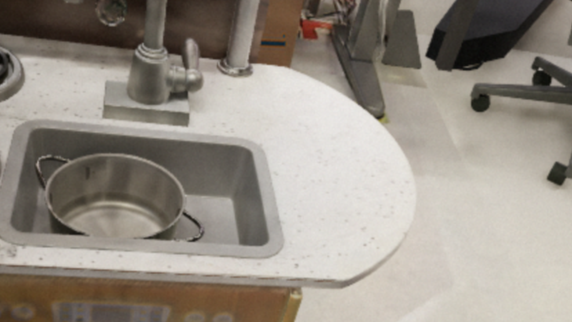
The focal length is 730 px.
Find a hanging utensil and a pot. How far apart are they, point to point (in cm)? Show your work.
Hanging utensil: at (112, 2), depth ≈ 80.6 cm
Pot: at (149, 201), depth ≈ 75.3 cm
Offset in the image plane ≈ 22.5 cm
Depth offset = 80.6 − 75.3 = 5.3 cm
Total distance = √(offset in the image plane² + depth offset²) = √(22.5² + 5.3²) = 23.1 cm
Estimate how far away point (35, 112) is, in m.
0.75
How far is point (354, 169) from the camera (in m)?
0.79
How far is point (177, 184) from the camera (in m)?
0.71
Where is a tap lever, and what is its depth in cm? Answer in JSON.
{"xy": [191, 79], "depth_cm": 77.3}
